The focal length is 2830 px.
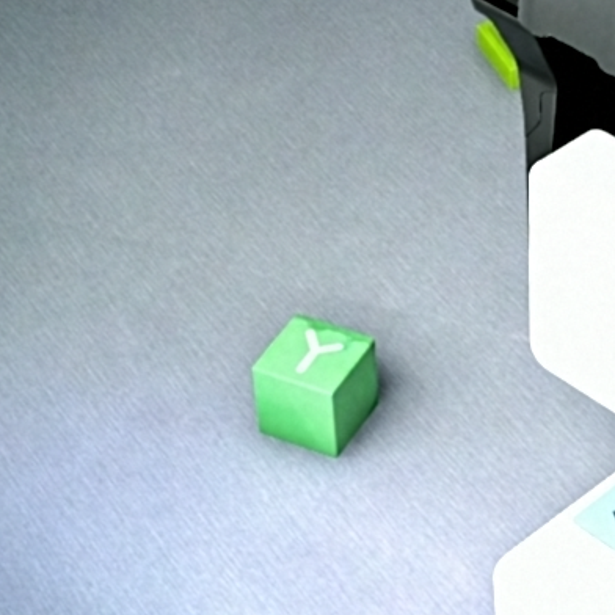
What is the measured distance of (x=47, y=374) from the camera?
94.1cm

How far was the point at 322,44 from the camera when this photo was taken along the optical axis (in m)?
1.072

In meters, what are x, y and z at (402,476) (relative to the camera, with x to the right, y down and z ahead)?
(0.030, 0.053, 0.893)

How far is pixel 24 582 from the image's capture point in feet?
2.853

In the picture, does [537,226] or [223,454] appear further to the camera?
[223,454]

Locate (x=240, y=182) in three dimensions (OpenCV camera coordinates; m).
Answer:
(-0.024, -0.045, 1.011)

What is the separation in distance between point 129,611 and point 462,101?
0.888 ft

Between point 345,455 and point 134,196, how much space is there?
0.514 feet

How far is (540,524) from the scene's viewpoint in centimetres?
87.3

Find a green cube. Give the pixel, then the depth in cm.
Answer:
[316,377], 88.8 cm

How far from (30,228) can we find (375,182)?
123mm

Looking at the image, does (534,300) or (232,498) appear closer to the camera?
(534,300)

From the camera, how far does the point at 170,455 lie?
0.908 m

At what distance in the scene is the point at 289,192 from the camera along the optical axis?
1006mm

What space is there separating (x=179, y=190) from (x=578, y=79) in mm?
248

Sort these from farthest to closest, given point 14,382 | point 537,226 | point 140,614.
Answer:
point 14,382, point 140,614, point 537,226

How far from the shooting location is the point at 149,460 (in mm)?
907

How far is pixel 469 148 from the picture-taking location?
101.8cm
